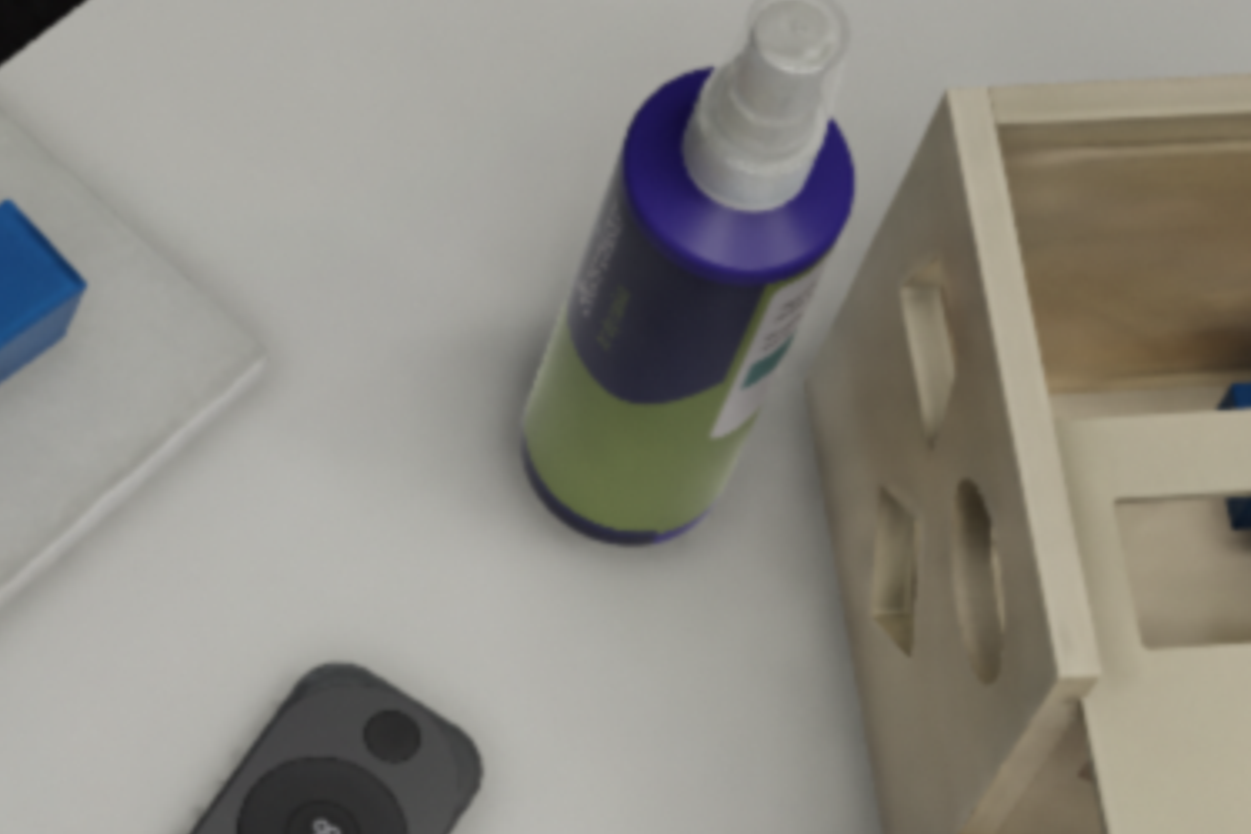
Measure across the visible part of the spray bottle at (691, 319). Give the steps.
Real size ≈ 4.9 cm
Edges: (577, 272), (783, 358)
Apparent size = √((783 - 577)² + (358 - 272)²) = 223 px
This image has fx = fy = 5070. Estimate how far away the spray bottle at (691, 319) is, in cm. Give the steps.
Distance from the camera = focal length · real size / apparent size = 5070 · 4.9 / 223 = 111.4 cm
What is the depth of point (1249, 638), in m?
1.20
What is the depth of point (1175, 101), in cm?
109.8
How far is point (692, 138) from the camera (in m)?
1.07
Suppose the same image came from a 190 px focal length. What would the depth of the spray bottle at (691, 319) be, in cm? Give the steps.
Distance from the camera = focal length · real size / apparent size = 190 · 4.9 / 223 = 4.2 cm
